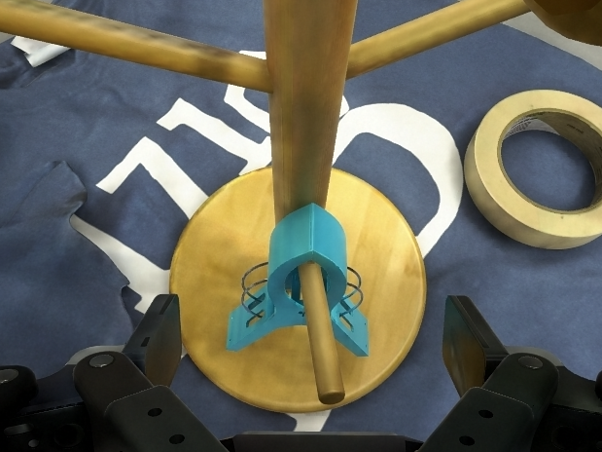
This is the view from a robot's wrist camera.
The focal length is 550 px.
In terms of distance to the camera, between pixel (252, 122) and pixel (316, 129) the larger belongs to pixel (252, 122).
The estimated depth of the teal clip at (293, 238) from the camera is 22 cm.
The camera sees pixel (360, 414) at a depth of 33 cm.
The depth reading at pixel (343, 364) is 33 cm.
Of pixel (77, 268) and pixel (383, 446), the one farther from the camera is pixel (77, 268).
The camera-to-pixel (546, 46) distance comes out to 43 cm.
